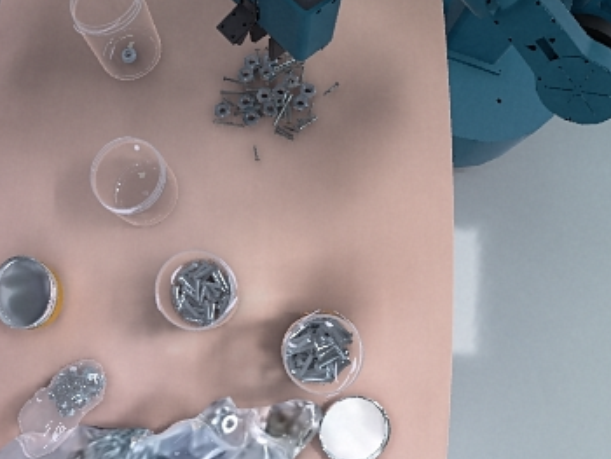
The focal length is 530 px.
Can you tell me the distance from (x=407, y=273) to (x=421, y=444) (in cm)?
21.0

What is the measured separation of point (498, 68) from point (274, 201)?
0.812 m

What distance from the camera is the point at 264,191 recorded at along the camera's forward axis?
0.626m

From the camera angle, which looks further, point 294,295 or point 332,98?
point 332,98

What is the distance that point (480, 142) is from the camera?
1.149 m

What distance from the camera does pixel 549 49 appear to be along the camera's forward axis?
36.3 cm

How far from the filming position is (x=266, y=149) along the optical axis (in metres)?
0.635

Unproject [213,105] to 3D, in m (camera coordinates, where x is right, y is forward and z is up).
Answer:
(-0.114, 0.640, 0.155)

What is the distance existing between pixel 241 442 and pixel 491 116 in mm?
928

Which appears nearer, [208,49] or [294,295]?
[294,295]

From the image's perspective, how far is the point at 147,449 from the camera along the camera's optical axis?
1.769ft

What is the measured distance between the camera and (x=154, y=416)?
1.888ft

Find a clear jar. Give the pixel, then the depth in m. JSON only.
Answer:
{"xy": [164, 281], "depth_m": 0.557}

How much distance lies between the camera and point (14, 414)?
1.845 feet

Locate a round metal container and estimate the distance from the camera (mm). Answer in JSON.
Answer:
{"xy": [34, 290], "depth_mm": 561}

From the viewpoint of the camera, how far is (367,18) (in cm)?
67.4

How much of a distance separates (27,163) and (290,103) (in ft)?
1.144

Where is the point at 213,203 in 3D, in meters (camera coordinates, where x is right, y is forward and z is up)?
(-0.109, 0.620, 0.032)

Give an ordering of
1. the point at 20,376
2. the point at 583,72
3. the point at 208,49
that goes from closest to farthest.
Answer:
the point at 583,72 < the point at 20,376 < the point at 208,49
